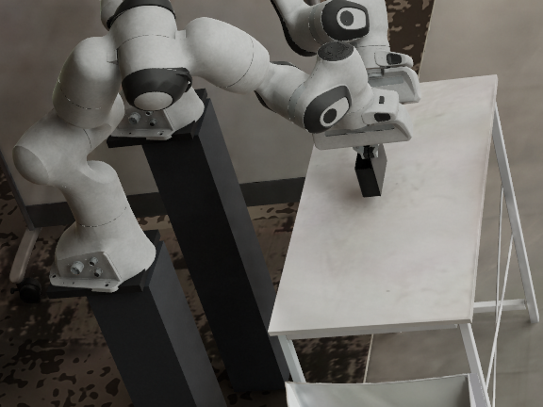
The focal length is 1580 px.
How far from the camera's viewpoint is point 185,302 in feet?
11.04

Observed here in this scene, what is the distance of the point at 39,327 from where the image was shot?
176.43 inches

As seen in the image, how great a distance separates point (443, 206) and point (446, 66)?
181.8 cm

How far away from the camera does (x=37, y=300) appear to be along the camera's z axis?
14.960ft

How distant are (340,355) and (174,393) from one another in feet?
2.68

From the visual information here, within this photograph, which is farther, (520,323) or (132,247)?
(520,323)

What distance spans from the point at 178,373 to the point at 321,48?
0.78 metres

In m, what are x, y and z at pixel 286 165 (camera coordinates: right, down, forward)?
(0.040, -0.105, 4.350)

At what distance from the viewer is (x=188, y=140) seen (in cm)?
355.8

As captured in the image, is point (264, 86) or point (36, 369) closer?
point (264, 86)

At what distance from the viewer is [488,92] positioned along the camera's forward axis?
3510mm

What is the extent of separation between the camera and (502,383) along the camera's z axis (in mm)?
3866

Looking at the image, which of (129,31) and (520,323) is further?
(520,323)

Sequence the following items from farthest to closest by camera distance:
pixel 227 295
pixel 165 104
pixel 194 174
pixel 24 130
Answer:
pixel 24 130
pixel 227 295
pixel 194 174
pixel 165 104

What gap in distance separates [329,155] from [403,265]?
0.44m

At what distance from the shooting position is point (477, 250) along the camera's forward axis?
3115 millimetres

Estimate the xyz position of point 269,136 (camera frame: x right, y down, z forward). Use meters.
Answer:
(-0.006, -0.183, 4.293)

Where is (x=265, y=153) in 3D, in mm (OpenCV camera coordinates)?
(-17, -138, 4334)

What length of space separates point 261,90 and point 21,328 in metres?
1.71

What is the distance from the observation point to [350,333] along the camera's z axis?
3.06 meters

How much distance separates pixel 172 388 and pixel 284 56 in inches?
43.87

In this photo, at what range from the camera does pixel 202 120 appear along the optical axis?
11.761 ft

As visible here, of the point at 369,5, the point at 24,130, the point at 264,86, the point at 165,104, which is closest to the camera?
the point at 165,104
